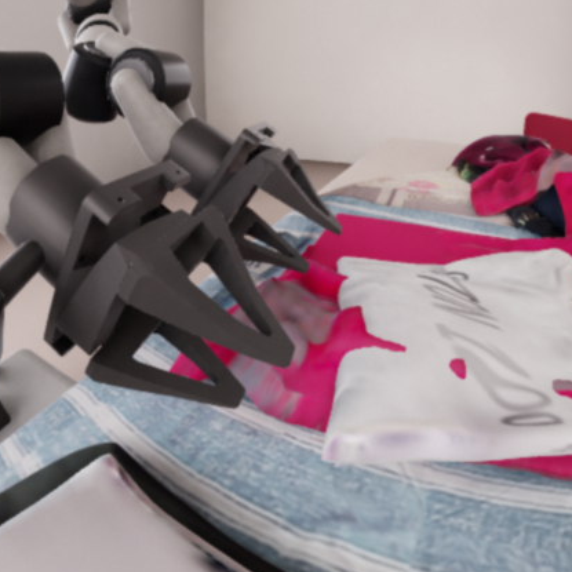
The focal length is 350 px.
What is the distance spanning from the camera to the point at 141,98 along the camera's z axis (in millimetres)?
210

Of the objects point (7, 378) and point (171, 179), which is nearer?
point (171, 179)

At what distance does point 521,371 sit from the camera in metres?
0.208

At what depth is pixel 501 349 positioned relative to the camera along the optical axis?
22.3 cm

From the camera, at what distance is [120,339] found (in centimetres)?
16.1

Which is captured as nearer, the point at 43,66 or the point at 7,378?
the point at 43,66

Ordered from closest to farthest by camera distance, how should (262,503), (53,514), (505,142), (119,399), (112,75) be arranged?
(53,514) → (262,503) → (112,75) → (119,399) → (505,142)

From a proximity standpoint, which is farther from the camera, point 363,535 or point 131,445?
point 131,445

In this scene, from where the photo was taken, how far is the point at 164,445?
22.0 centimetres

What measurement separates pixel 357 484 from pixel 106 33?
38.2 cm

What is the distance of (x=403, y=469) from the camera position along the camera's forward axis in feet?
0.666

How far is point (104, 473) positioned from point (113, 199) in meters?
0.144

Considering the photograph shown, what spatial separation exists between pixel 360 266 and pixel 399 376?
17.3 centimetres

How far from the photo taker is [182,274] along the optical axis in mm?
125

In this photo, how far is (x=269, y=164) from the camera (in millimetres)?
223

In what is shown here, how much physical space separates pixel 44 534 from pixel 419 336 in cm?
25.2

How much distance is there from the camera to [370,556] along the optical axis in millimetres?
154

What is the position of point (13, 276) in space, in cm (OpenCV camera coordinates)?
(-10.6, 0.1, 10.9)

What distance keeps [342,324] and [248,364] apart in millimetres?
74

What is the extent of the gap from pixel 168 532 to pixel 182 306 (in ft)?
0.371

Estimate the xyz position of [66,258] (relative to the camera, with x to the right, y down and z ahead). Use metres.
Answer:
(-0.085, -0.008, 0.119)

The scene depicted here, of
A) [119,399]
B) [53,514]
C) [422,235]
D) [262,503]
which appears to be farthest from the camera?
[422,235]

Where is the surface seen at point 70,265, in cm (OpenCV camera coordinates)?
(-8.4, -0.5, 12.0)
